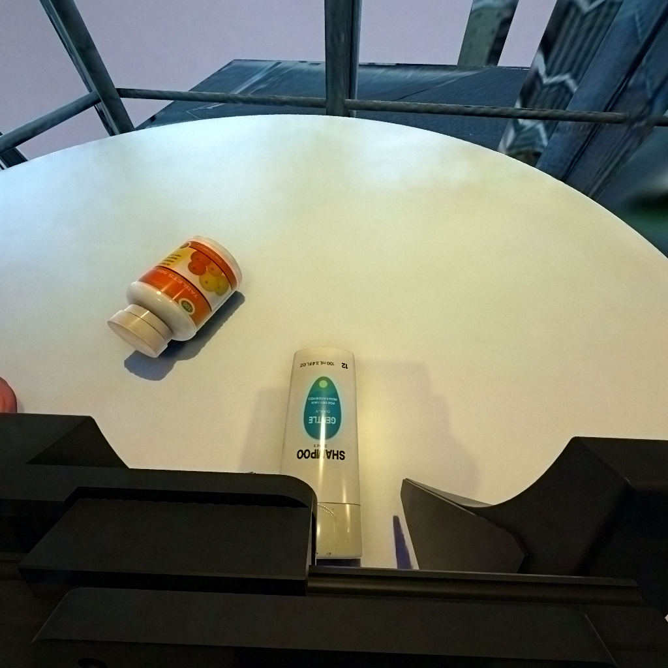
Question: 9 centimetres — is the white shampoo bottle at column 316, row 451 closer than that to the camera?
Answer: no

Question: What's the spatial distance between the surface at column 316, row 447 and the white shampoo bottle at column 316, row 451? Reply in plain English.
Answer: Between the surface at column 316, row 447 and the white shampoo bottle at column 316, row 451, the distance is 0.2 centimetres.

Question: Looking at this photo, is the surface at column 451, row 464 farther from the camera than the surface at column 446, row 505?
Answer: yes

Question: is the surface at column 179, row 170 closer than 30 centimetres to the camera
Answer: no

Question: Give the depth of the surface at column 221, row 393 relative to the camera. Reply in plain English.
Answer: From the look of it, the surface at column 221, row 393 is 21.4 centimetres from the camera.

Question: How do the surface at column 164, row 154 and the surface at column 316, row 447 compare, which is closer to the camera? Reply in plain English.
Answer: Out of the surface at column 164, row 154 and the surface at column 316, row 447, closest to the camera is the surface at column 316, row 447.

